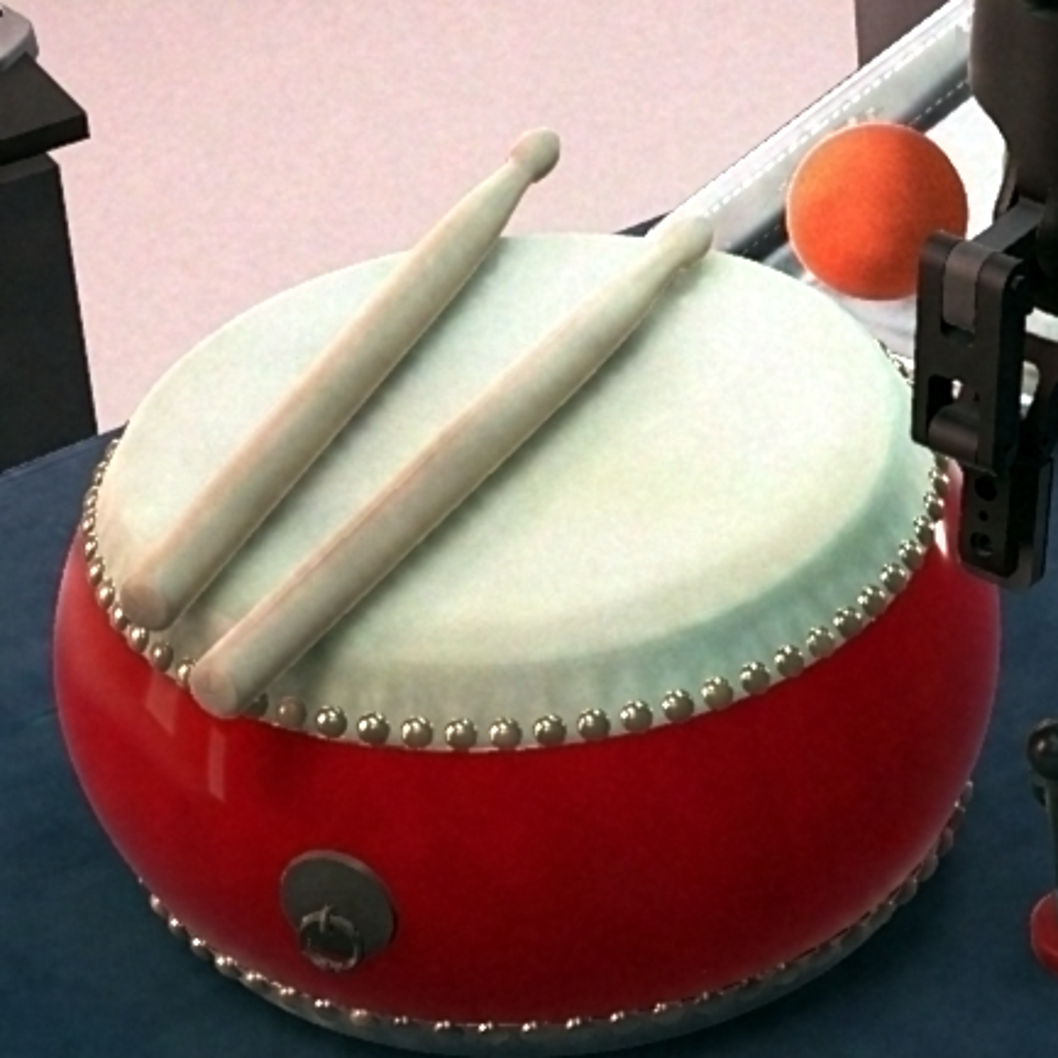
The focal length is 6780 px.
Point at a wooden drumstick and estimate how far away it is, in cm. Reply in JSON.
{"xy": [516, 406], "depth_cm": 174.3}
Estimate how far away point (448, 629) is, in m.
1.688
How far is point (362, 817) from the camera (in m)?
1.685
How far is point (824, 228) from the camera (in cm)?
200.9
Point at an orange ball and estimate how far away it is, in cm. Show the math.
Position in the image: (846, 201)
Edge pixels: (816, 276), (933, 141)
Span in the image = √((933 − 816)² + (276 − 141)²) = 179 px
Real span ≈ 5.3 cm
Depth = focal length × real span / span in the image = 6780 × 5.3 / 179 = 200.7 cm
